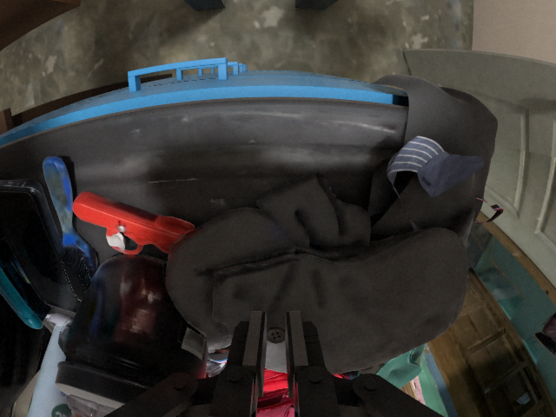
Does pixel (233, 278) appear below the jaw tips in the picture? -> No.
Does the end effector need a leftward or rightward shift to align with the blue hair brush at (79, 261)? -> Left.
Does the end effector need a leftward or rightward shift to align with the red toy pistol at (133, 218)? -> Left.
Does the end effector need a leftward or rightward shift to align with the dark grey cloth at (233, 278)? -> Left.
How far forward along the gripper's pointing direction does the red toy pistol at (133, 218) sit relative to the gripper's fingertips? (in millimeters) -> Roughly 54 mm.
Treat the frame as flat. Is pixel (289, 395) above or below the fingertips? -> Below.
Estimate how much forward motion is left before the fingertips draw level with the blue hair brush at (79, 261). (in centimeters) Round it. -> Roughly 6 cm.
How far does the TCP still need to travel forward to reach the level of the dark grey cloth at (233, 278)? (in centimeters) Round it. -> Roughly 4 cm.
